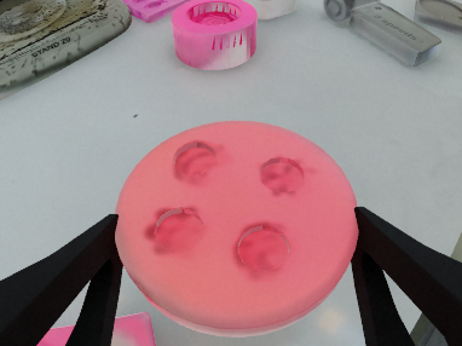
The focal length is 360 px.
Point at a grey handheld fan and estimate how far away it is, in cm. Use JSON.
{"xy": [361, 11], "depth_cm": 34.8}
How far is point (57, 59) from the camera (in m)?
0.299
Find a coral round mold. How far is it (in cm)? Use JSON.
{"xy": [283, 201], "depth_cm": 11.2}
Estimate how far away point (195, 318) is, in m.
0.085
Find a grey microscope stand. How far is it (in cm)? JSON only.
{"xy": [6, 44], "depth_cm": 30.7}
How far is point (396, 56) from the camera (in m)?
0.324
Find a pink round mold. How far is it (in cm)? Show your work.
Pixel: (223, 36)
Opposite edges: (173, 33), (256, 33)
Apparent size = 256 - 173 = 83 px
Real size ≈ 7.0 cm
Distance from the camera = focal length * real size / apparent size = 360 * 7.0 / 83 = 30.4 cm
